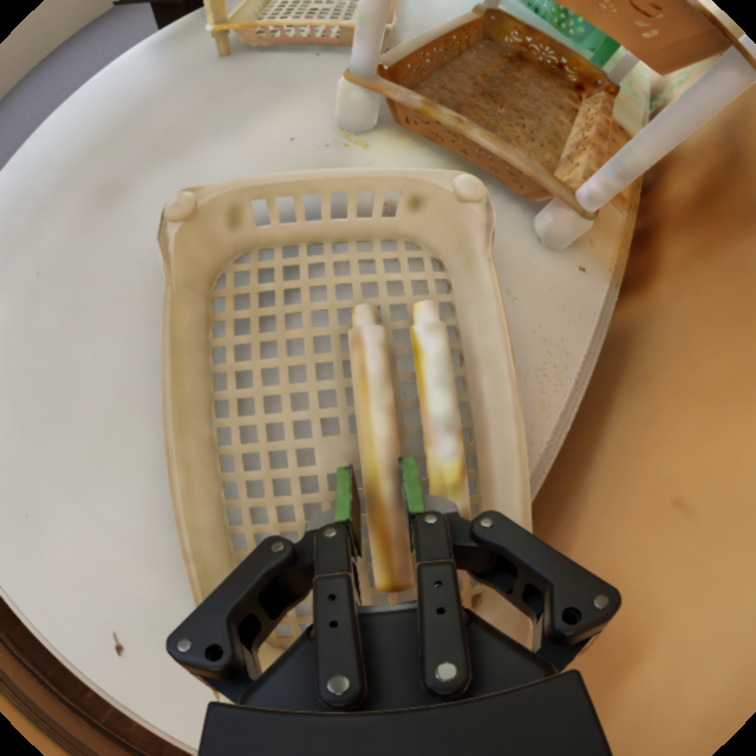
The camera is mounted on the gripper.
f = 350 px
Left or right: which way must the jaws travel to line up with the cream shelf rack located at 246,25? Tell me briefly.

Left for the cream shelf rack located at 246,25.

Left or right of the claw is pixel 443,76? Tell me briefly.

Right!

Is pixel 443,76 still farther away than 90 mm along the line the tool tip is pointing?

Yes

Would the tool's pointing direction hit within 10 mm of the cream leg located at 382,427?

No

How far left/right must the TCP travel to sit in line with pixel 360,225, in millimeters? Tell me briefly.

It comes to 6 mm left.

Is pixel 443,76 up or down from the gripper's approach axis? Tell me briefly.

It's up in the gripper's frame.

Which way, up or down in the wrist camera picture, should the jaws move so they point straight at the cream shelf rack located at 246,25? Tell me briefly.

I'd say up.

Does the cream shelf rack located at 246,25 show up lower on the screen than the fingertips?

No.

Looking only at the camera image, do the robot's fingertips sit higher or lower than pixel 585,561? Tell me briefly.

In the camera image, the robot's fingertips appear higher than pixel 585,561.

